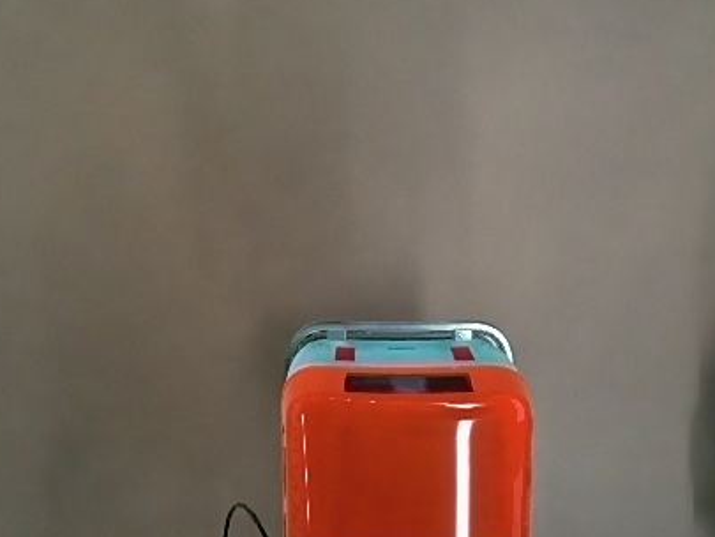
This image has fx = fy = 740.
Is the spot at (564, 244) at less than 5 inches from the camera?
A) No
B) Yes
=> A
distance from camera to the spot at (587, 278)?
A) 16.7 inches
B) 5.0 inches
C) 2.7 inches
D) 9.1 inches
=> D
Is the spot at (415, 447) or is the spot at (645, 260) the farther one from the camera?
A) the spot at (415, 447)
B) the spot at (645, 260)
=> B
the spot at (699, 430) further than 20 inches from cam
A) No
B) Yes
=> A
